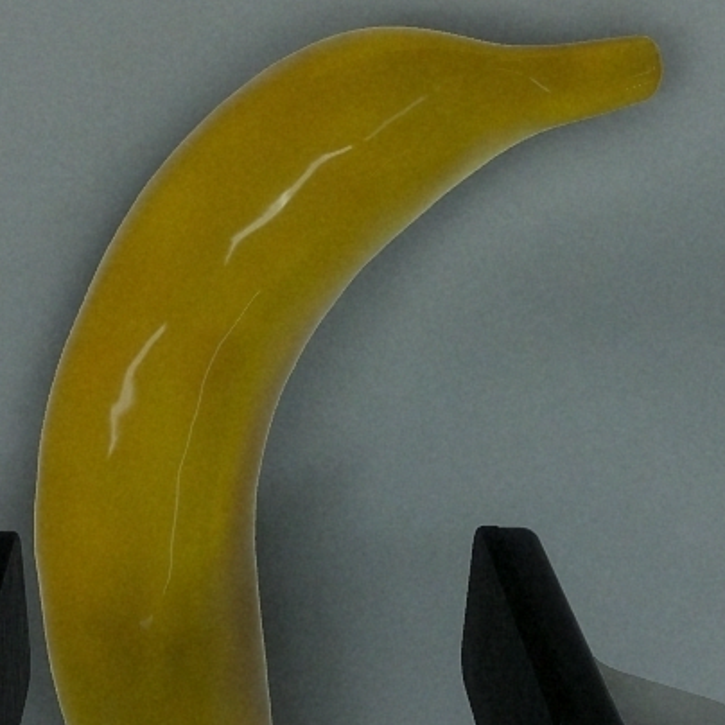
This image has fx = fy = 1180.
Relative to the gripper's current aim, how far over and up or down is pixel (x=61, y=164)? I need it in centimetres.
left by 3.0, up by 3.2
Could you tell me how far to the left or right the yellow banana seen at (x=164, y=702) is from the fingers? I need it in centimetres.
left by 1.2
Please give the horizontal and the vertical move that line up the jaws with pixel (x=514, y=203). I need it in centimetres.
right by 4.7, up by 2.6
The yellow banana relative to the end effector axis, up/down, as seen from the wrist camera? I need it in centimetres.
down by 4.8
Estimate the distance between the camera and the yellow banana. I need it in centimetres.
19.7
Estimate depth: pixel (x=61, y=164). I need it in centimetres.
19.9
Compute the distance along the gripper's forward axis from the finger tips to pixel (x=514, y=203). I need it in centimetres.
7.5
